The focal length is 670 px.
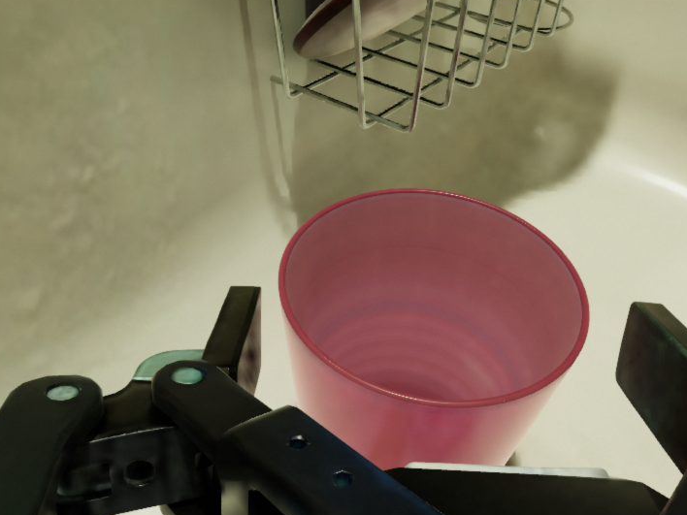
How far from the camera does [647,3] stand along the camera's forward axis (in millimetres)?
335

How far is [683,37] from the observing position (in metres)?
0.33

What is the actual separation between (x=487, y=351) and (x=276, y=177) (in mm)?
105

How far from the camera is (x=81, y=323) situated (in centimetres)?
20.2

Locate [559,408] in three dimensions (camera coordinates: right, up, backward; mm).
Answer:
(79, -55, -246)

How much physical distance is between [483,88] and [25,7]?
10.49 inches

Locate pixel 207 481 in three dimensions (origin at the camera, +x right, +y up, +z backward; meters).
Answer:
(-0.023, -0.038, -0.114)

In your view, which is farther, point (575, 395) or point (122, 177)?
point (575, 395)

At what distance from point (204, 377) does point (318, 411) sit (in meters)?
0.06

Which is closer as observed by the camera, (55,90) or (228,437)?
(228,437)

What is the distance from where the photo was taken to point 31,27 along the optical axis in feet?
0.52

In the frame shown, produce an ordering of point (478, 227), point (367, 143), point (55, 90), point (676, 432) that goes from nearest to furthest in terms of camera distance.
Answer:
point (676, 432) < point (55, 90) < point (478, 227) < point (367, 143)

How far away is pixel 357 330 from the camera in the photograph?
0.22m

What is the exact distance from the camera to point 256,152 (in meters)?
0.24

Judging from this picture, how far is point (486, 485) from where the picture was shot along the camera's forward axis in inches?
3.67

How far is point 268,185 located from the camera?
25.6cm

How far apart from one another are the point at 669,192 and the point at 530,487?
29.3 centimetres

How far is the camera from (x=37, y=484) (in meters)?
0.09

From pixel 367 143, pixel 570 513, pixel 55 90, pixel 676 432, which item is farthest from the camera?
pixel 367 143

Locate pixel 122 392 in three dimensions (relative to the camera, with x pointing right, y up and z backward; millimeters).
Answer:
(-38, -23, -116)

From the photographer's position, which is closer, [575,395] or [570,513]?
[570,513]

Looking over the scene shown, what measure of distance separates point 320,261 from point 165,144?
62 mm

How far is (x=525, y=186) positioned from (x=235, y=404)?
278 millimetres
